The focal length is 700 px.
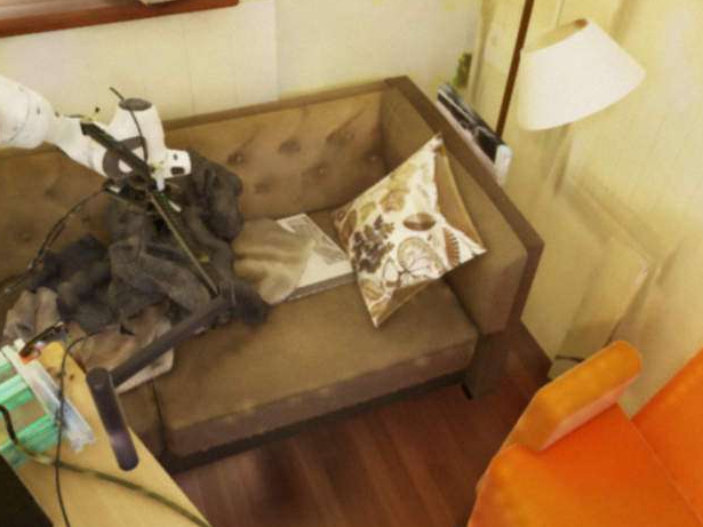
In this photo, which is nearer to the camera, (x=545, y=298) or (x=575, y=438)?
(x=575, y=438)

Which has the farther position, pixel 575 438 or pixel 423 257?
pixel 423 257

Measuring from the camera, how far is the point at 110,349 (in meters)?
1.710

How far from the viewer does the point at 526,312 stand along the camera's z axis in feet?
7.834

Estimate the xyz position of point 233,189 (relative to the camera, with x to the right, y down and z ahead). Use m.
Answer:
(-0.311, -0.196, 1.851)

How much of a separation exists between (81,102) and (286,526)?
50.11 inches

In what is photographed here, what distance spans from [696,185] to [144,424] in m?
1.357

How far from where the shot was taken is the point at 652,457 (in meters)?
1.487

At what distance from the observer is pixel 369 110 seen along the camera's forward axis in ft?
6.921

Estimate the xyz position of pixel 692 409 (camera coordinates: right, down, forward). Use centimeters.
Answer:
(72.9, 31.3, 149.3)

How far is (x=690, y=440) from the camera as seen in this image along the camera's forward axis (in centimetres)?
150.1

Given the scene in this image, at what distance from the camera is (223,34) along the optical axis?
1.922 metres

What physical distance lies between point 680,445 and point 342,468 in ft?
2.992

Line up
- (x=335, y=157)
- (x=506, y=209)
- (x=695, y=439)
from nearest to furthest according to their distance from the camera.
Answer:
(x=695, y=439) < (x=506, y=209) < (x=335, y=157)

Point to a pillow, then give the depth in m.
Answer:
[394, 216], 1.845 m

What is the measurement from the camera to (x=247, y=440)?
193.1 centimetres

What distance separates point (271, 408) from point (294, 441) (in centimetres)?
41.9

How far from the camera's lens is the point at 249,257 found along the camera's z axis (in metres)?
1.961
